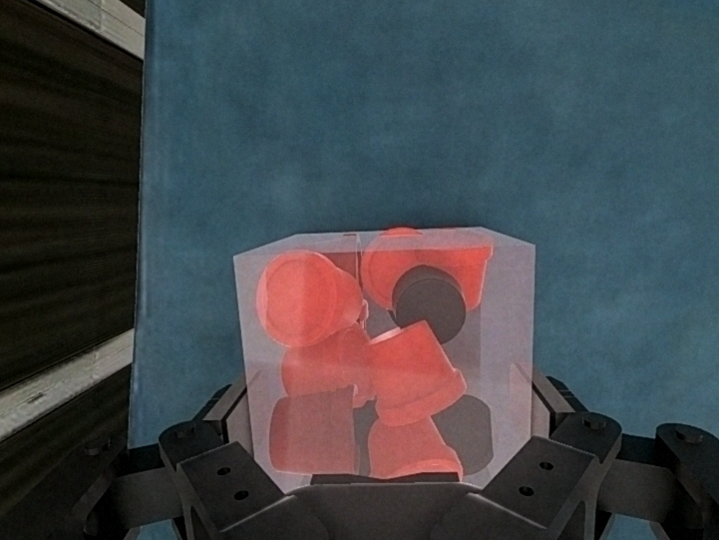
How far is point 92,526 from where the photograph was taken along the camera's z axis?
10.0 centimetres

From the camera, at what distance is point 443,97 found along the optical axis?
183 millimetres

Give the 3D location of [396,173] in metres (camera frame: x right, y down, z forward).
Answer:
(0.017, -0.043, 0.190)

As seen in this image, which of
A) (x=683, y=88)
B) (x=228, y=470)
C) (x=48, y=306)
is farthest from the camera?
(x=48, y=306)

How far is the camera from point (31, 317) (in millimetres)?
554

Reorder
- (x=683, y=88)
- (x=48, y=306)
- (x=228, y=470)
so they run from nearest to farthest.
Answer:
(x=228, y=470) → (x=683, y=88) → (x=48, y=306)

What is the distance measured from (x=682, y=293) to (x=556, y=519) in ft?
0.559

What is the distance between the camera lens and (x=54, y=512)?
8.2cm

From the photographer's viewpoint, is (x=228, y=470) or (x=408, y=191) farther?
(x=408, y=191)

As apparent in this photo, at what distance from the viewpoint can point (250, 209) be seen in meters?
0.199

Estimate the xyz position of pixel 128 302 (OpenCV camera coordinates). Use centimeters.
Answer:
(-40.0, 5.8, 75.6)

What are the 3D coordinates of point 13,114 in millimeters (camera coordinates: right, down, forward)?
(-372, -167, 480)

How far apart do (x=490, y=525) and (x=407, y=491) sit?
0.024m

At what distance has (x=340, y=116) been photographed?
18.8cm

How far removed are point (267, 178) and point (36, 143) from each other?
473 mm

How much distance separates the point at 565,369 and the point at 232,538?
17.9cm

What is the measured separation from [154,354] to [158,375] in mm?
11

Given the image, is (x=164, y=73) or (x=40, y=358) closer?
(x=164, y=73)

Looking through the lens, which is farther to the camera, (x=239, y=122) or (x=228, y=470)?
(x=239, y=122)

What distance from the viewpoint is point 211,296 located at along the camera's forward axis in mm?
207

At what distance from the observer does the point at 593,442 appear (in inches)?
3.61

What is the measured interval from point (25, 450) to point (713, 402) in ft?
2.216

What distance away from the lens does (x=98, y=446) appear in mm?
101
